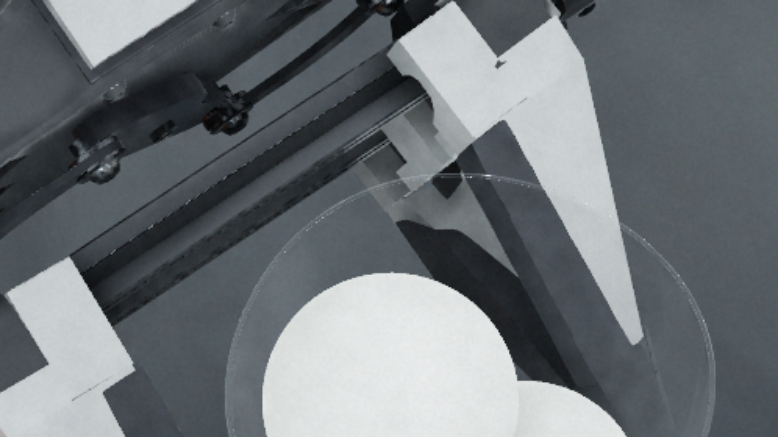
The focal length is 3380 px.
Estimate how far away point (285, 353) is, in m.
0.510
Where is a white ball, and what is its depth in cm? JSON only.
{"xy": [375, 370], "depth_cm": 50.0}
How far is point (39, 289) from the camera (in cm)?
53.7
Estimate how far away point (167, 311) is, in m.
0.742
